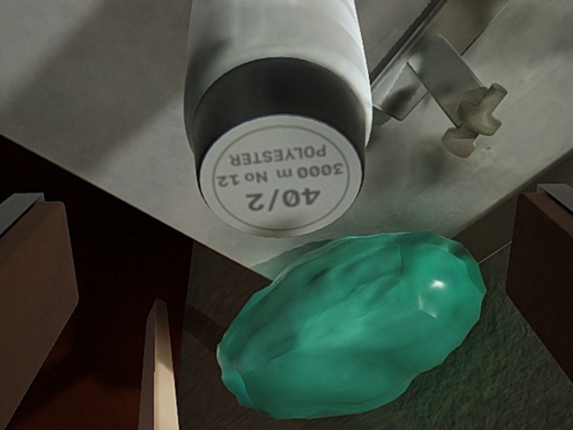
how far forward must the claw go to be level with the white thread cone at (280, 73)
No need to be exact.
3 centimetres

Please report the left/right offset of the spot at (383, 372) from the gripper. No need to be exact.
Right 5 centimetres

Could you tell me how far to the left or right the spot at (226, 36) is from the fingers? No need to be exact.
Left 1 centimetre

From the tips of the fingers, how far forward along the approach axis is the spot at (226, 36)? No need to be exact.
5 centimetres

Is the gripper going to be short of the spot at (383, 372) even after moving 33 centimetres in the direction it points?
No

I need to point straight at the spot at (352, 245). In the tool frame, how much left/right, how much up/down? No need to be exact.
Right 3 centimetres, then down 8 centimetres

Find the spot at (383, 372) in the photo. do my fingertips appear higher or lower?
Higher

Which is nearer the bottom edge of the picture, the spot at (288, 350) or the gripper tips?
The spot at (288, 350)

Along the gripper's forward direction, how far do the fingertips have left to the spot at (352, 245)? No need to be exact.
18 centimetres

